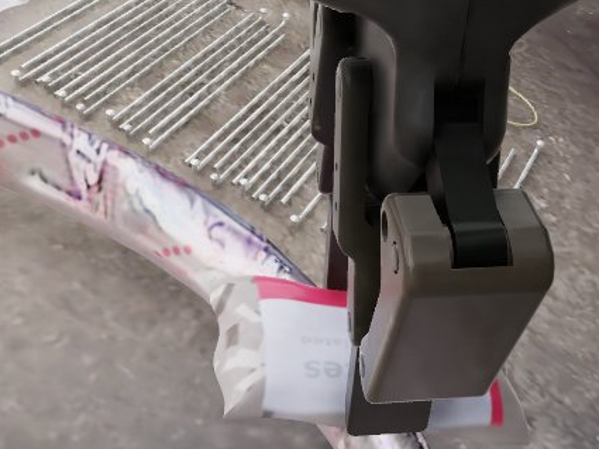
Is the thin metal rod @ (188, 89) farther from the camera than the surface at (395, 299)? (Y/N) Y
Quick one: the surface at (224, 258) or the surface at (248, 109), which is farther out from the camera? the surface at (248, 109)
Please tell me the depth of the surface at (159, 6) as seen from the camera. A rough figure will do. 60 cm
